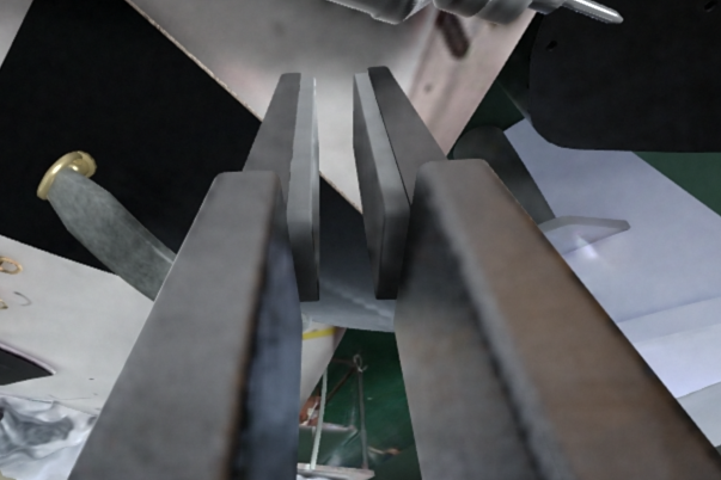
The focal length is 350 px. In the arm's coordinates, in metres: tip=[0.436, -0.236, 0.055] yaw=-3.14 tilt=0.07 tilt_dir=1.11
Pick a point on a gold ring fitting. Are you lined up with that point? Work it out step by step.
Gold ring fitting: at (84, 164)
Going straight down, the gripper lands at: (333, 30)
Error right in the image ~ -0.094 m
Error up in the image ~ -0.029 m
Image right, in the arm's axes = (cos(yaw), sin(yaw)) = (cos(-3.14), sin(-3.14)) = (-1.000, -0.002)
Image up, in the arm's axes = (-sin(yaw), cos(yaw)) = (0.002, -1.000)
Move = error right * image right + error up * image up = -0.094 * (-1.000, -0.002) + (-0.029) * (0.002, -1.000) = (0.094, 0.029) m
Goal = tip + move = (0.436, -0.236) + (0.094, 0.029) = (0.530, -0.207) m
Length of the move = sqrt(0.094**2 + 0.029**2) = 0.098 m
Lined up (within 0.02 m)? 0.098 >= 0.02, so no
